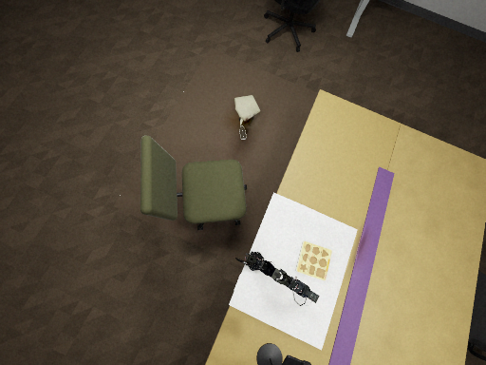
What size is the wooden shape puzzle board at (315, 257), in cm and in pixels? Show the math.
Actual size ≈ 18.9 cm
Opposite edges: (309, 276), (319, 245)
Apparent size = √((319 - 309)² + (276 - 245)²) = 33 px
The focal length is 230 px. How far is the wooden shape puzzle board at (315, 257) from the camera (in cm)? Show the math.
Depth = focal length · actual size / apparent size = 230 · 18.9 / 33 = 131.7 cm
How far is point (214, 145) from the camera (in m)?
2.333
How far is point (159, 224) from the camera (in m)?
2.102
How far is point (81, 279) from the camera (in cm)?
194.6
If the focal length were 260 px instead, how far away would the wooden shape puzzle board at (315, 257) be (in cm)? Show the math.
Depth = focal length · actual size / apparent size = 260 · 18.9 / 33 = 148.9 cm
